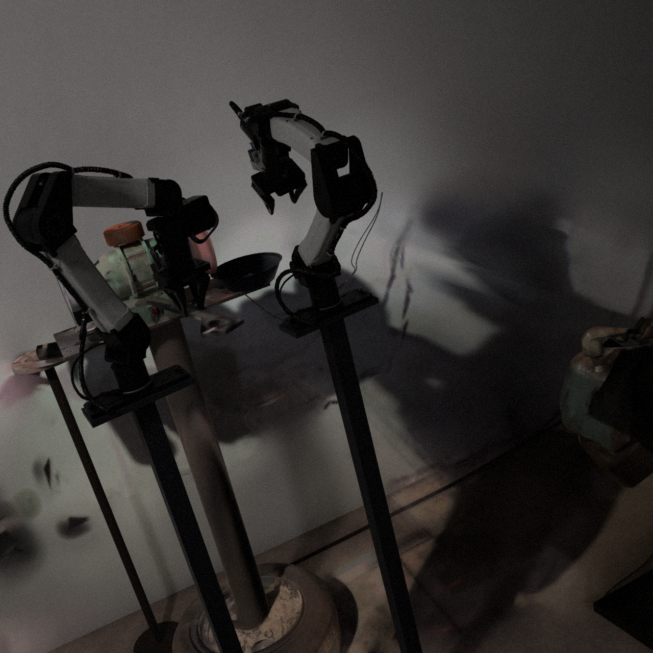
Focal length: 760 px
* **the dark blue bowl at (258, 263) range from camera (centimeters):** 204
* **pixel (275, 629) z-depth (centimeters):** 228
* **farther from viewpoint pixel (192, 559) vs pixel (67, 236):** pixel (192, 559)
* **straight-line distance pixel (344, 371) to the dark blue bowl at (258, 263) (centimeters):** 50
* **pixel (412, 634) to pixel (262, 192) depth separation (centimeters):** 37
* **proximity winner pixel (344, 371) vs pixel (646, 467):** pixel (344, 371)
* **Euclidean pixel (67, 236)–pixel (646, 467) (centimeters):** 154
